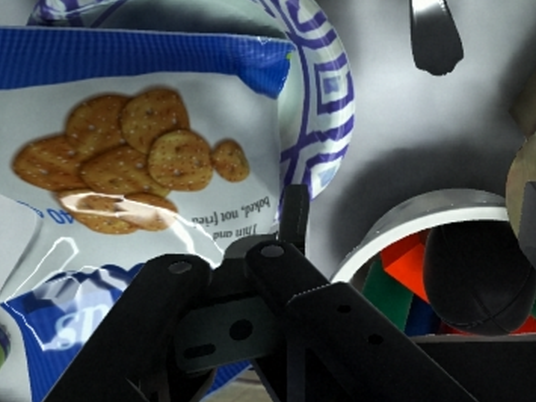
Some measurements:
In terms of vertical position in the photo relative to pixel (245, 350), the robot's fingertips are further up.
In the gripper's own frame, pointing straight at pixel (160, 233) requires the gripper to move down.
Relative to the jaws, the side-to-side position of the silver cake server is 2.4cm right.
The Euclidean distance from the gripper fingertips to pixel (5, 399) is 39.5cm.
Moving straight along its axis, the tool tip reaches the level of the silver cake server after 8.4cm.
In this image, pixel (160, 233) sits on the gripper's left.
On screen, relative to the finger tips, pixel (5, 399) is lower.
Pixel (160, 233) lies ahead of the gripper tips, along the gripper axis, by 5.8cm.
